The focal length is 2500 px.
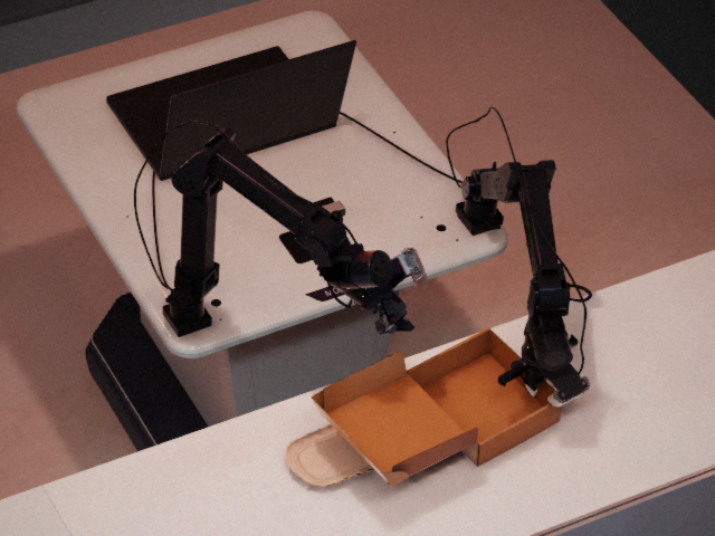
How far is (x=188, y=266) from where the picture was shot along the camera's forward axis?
436.3 cm

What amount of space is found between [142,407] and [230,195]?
63.7 cm

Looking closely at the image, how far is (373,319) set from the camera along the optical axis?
486.5 centimetres

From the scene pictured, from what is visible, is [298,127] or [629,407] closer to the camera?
[629,407]

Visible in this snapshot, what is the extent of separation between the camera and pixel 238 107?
4.68m

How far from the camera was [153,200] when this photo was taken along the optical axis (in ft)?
15.50

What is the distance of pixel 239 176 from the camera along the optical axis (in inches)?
163.50

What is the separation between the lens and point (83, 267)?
5668 millimetres

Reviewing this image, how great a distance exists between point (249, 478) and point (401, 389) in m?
0.31

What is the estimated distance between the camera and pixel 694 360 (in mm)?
4482

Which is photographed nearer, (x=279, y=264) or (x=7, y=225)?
(x=279, y=264)

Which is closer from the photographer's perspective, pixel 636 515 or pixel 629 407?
pixel 636 515

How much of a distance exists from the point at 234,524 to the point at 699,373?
90.3cm

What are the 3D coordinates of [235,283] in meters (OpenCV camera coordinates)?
(-0.224, 0.028, 4.580)

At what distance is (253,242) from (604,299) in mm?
661

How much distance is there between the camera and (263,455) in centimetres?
426.5

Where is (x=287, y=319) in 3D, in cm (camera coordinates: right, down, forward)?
(-12.6, 9.4, 453.1)

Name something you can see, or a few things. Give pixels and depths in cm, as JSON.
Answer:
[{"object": "open laptop", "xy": [308, 99], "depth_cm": 477.6}, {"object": "brown cardboard box", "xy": [472, 403], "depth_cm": 436.9}]
